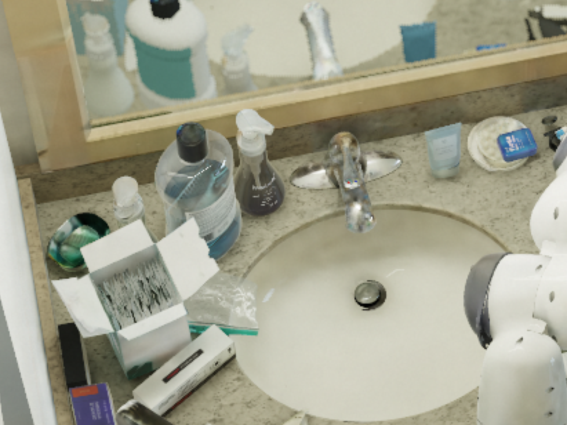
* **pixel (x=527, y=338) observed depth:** 3.89 m
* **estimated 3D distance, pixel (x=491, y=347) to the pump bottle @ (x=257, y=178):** 0.81 m
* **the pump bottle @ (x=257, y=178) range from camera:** 4.63 m
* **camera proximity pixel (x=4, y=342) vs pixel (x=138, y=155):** Pixel (x=4, y=342)
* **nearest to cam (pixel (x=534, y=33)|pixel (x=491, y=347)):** Pixel (x=491, y=347)
